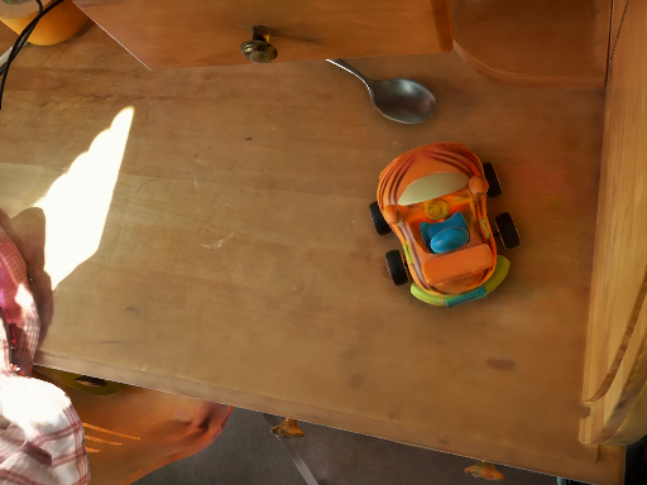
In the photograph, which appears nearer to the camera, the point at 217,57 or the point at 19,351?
the point at 217,57

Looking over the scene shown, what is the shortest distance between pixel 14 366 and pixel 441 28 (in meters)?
0.47

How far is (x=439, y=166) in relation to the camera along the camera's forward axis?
423mm

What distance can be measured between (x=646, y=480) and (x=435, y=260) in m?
0.42

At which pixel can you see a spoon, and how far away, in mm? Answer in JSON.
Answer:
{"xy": [391, 95], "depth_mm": 511}

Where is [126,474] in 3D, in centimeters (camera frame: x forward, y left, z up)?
(59.1, 19.5, -23.0)

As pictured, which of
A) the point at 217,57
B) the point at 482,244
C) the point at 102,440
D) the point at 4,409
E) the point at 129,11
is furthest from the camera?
the point at 102,440

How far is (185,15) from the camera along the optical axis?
1.094 ft

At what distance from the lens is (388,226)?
0.46 meters

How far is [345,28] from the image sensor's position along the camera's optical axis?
0.33 meters

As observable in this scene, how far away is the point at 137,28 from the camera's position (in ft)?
1.16

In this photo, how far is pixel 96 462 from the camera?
63.1cm

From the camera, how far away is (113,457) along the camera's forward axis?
649 millimetres

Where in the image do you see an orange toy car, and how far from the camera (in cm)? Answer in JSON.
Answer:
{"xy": [440, 249], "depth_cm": 41.2}

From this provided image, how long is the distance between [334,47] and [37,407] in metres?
0.43

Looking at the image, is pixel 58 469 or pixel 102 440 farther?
pixel 102 440

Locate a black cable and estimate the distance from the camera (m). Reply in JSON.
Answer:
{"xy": [28, 29], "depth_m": 0.551}

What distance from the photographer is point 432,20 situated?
31.3cm

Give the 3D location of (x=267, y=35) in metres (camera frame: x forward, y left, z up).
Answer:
(0.337, 0.032, 0.117)

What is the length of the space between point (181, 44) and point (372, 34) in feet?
0.39
